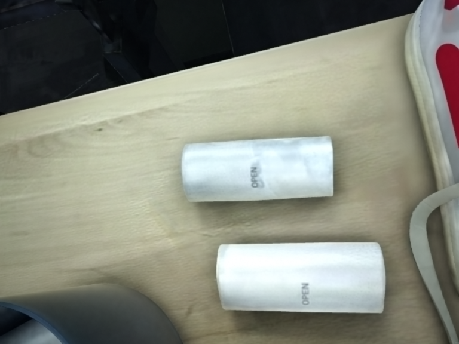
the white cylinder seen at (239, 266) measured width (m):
0.03
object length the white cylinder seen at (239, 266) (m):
0.08
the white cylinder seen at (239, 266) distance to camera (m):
0.18
